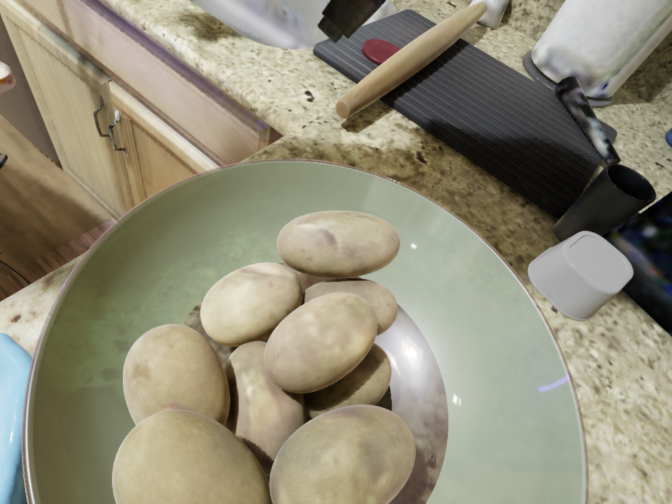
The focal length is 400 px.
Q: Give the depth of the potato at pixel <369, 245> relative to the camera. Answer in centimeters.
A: approximately 28.0 cm
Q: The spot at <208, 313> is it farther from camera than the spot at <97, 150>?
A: no
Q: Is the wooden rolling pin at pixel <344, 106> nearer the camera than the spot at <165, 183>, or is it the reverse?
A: the wooden rolling pin at pixel <344, 106>
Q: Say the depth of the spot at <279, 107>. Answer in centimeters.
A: approximately 49.4 cm
